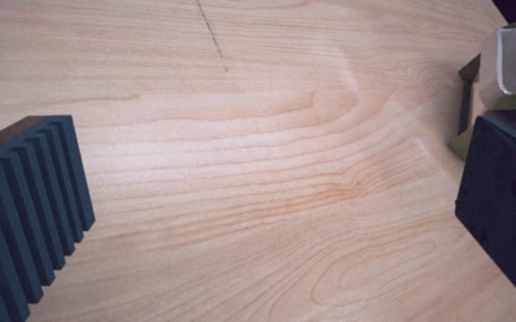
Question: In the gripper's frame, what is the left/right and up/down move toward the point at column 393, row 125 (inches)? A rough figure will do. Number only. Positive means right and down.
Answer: 4, 3

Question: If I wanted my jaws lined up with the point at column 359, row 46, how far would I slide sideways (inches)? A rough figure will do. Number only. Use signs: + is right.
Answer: 4

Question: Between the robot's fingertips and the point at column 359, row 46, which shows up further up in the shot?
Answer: the point at column 359, row 46

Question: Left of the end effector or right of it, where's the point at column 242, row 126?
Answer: left

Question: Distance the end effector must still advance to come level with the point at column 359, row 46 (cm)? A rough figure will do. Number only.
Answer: 30

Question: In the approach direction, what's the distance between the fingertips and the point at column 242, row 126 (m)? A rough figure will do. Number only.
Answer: 0.15

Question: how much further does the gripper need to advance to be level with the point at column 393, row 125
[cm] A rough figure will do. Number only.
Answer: 24

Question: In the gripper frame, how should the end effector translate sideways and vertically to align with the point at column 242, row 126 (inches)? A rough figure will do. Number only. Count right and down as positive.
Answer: -1, 2

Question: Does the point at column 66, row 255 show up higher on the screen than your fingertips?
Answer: no

